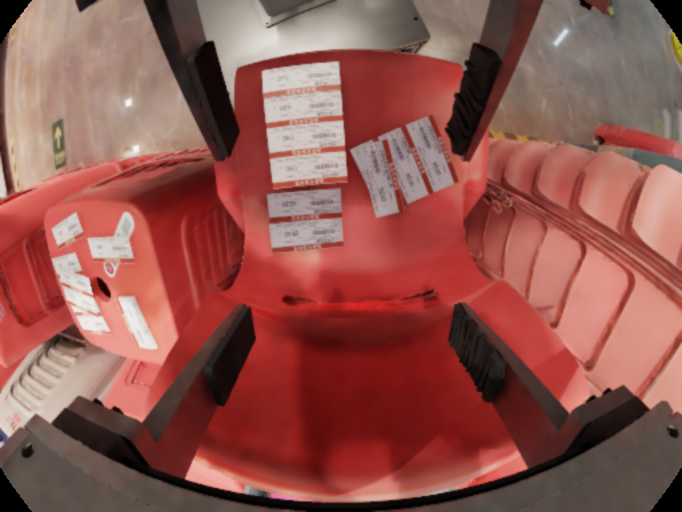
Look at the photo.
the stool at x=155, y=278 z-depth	11.9in
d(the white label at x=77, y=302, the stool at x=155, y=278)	8.5in
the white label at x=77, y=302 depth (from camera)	12.4in
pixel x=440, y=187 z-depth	13.1in
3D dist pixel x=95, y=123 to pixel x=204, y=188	49.0in
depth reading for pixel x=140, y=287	12.1in
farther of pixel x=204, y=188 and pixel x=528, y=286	pixel x=204, y=188
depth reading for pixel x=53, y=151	35.3in
